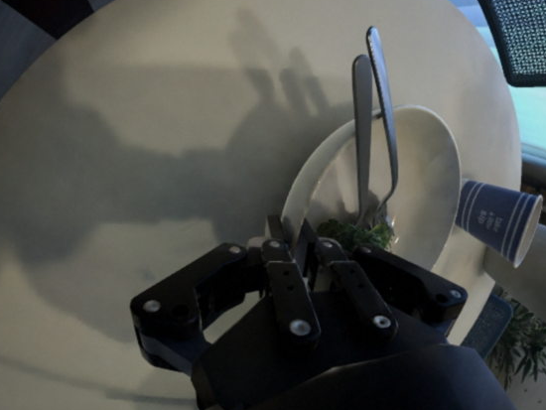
Are my finger tips less than 10 centimeters off from the blue cup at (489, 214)? (Y/N) Answer: N
